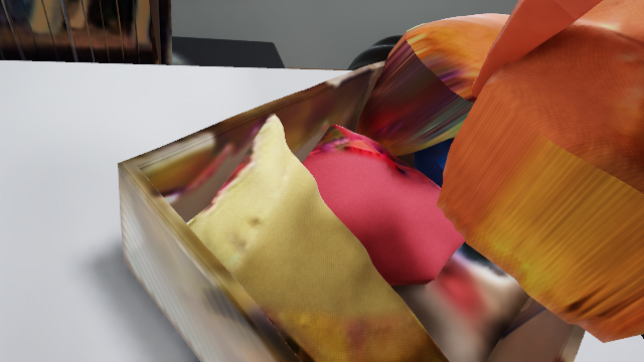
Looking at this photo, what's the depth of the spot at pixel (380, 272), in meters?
0.184 m
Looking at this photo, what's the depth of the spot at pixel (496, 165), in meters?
0.100 m
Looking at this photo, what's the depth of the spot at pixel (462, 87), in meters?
0.181 m
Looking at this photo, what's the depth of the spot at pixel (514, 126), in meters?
0.095 m
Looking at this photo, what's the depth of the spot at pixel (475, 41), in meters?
0.178 m
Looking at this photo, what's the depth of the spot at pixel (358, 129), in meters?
0.249 m
